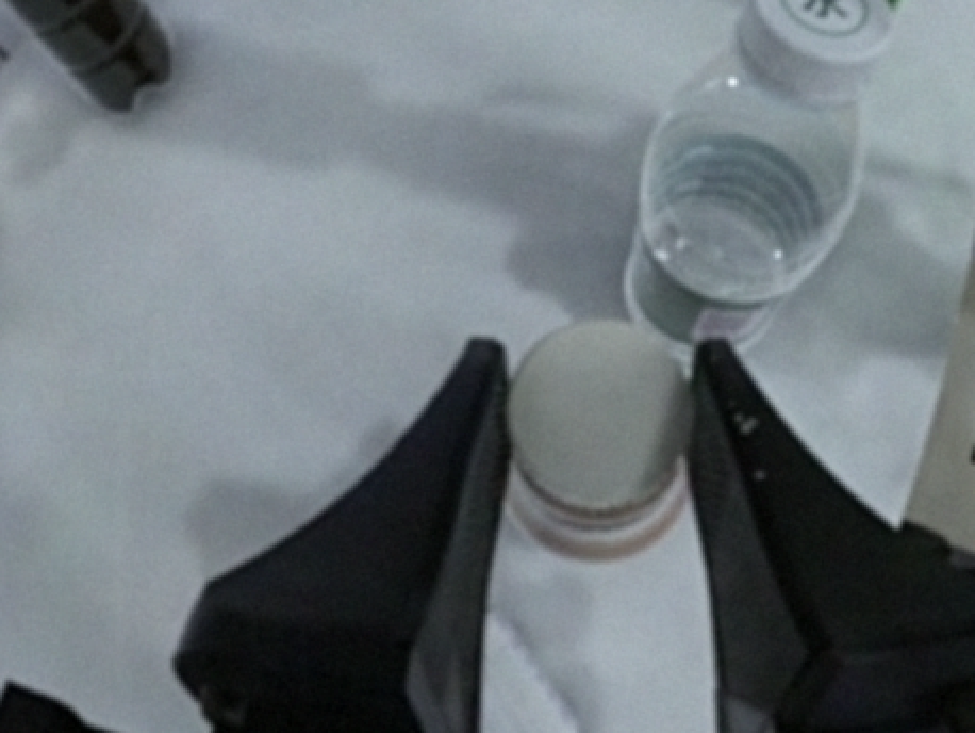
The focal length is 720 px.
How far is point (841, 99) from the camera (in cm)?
13.8
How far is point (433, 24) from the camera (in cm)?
34.7
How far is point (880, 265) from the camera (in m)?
0.30
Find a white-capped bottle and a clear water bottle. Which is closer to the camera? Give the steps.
White-capped bottle: pixel (626, 395), depth: about 11.5 cm
Clear water bottle: pixel (775, 165), depth: about 15.6 cm
Comparison: 11.5 < 15.6
Answer: white-capped bottle
